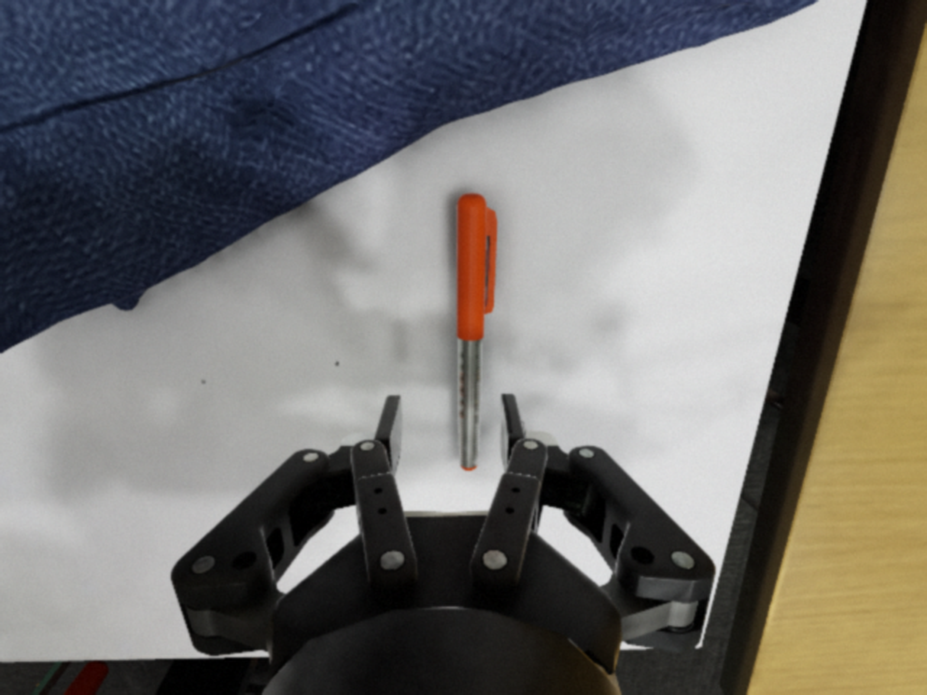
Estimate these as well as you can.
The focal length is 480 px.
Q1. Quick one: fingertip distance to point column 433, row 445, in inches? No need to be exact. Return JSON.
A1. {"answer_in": 2}

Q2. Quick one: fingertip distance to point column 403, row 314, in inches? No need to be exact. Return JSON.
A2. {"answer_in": 2}

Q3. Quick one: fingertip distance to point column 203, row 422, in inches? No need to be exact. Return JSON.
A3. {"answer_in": 5}

